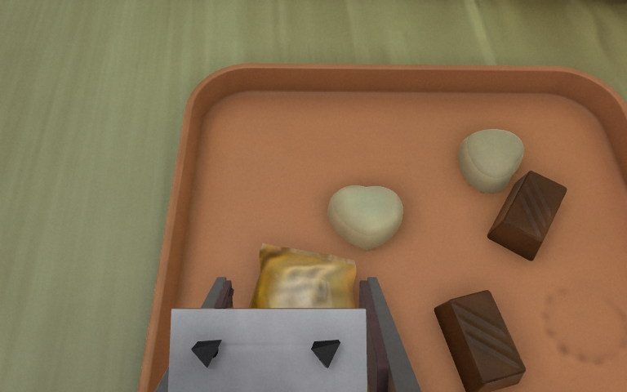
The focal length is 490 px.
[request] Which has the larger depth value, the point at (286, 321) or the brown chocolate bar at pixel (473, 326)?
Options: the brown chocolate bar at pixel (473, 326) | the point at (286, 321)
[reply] the brown chocolate bar at pixel (473, 326)
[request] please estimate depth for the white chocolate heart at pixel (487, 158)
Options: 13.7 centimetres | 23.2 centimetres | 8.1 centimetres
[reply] 23.2 centimetres
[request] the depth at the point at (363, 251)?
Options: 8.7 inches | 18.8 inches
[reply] 8.7 inches
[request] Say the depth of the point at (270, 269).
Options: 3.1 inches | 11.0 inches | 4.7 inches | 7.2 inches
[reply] 7.2 inches
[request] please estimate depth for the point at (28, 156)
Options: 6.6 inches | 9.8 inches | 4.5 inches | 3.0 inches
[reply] 9.8 inches
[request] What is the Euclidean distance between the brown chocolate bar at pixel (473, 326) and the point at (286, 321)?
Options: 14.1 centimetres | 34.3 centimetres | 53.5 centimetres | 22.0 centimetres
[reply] 14.1 centimetres
